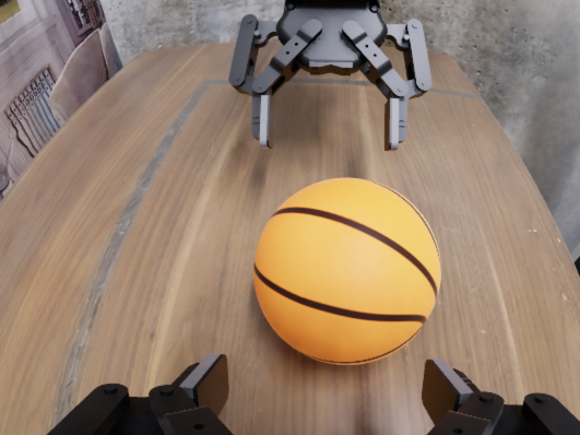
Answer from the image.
1. What's the actual width across the orange ball seen at [353, 302]? Tell me briefly.
The orange ball seen at [353, 302] measures 103 mm across.
2. distance camera the orange ball seen at [353, 302]
Use a full sentence.
From where the picture was taken, the orange ball seen at [353, 302] is about 158 mm away.
